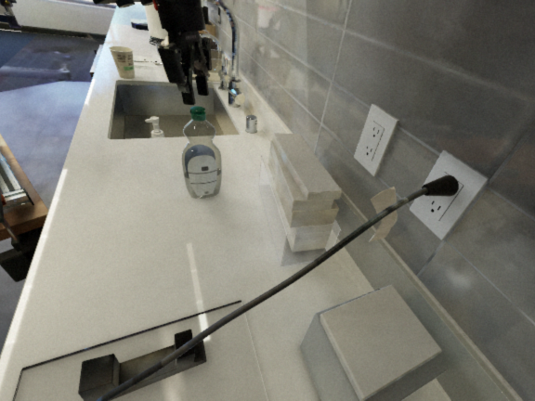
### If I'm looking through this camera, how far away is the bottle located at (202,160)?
59.1 cm

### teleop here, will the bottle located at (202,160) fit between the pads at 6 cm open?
no

